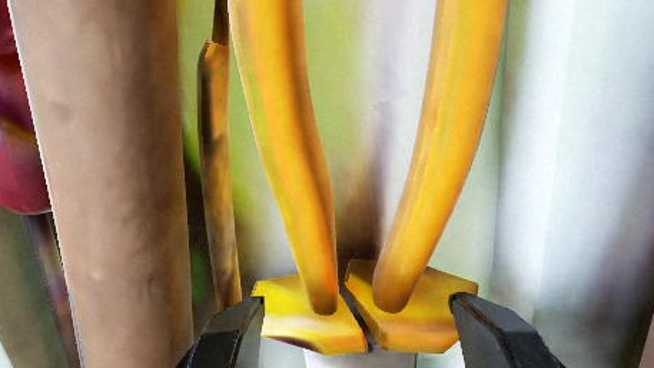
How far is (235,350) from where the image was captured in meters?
0.08

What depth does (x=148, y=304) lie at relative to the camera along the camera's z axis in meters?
0.12

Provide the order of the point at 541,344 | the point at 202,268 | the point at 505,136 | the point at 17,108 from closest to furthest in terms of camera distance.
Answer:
the point at 541,344, the point at 17,108, the point at 505,136, the point at 202,268

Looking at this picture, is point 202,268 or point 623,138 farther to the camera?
point 202,268

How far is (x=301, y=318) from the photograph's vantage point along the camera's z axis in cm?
12.8

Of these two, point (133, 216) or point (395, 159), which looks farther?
point (395, 159)

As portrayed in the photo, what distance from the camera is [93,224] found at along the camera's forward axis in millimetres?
103

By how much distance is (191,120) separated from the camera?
12.5 cm

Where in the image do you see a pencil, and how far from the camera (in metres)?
(216, 149), 0.120 metres

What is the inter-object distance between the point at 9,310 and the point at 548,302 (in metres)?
0.13

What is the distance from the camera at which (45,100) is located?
0.09 metres

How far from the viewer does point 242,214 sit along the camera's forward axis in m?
0.14

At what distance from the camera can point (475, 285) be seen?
0.14 m

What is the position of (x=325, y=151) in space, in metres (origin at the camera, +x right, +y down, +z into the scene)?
(0.000, -0.009, 0.129)

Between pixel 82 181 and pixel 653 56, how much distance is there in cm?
11.1

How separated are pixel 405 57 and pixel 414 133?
2.0 centimetres

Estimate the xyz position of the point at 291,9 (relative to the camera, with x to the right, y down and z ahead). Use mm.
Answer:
(-7, -34, 94)

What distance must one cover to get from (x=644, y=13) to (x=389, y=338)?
9.0 centimetres
